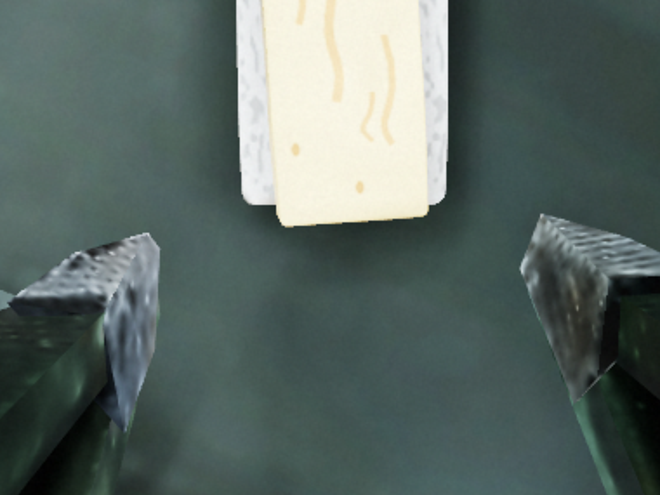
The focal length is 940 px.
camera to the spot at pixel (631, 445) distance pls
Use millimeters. The spot at pixel (631, 445) sits about 120 millimeters away.
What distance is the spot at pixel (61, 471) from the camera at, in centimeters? It's about 11.8 centimeters away.
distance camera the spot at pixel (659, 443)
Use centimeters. Roughly 12.0 centimeters from the viewpoint.
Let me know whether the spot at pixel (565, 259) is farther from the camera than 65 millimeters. yes
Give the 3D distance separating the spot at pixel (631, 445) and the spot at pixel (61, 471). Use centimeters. Somewhere around 7.2 centimeters.
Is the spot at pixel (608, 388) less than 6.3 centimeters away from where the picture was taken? no
